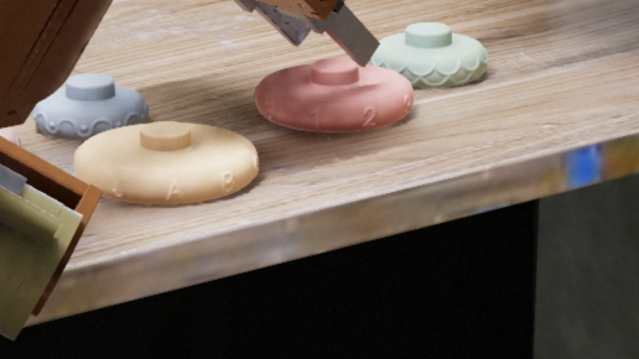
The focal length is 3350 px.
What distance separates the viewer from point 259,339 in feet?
8.680

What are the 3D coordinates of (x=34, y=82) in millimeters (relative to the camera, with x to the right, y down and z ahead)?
(-103, -35, 1214)

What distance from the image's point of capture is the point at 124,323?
2.558 m

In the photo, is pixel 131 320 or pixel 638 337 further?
pixel 638 337

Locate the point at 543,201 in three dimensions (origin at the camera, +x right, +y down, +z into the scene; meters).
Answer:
(0.188, 0.018, 2.823)

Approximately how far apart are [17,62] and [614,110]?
2.217 feet

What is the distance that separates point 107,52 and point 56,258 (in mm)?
592

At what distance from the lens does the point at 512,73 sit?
188.6 centimetres

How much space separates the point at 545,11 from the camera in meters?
2.013

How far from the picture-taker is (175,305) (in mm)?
2585

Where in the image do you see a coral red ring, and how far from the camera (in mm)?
(333, 108), 1773 mm

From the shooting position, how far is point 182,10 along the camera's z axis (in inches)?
79.49

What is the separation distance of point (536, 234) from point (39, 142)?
3.620ft

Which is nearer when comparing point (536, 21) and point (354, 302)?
point (536, 21)

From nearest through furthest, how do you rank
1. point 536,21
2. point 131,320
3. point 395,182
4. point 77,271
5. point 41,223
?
point 41,223 < point 77,271 < point 395,182 < point 536,21 < point 131,320

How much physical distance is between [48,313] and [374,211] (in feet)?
0.637

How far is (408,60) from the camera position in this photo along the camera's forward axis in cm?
185.6

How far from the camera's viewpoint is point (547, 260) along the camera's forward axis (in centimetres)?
283.2
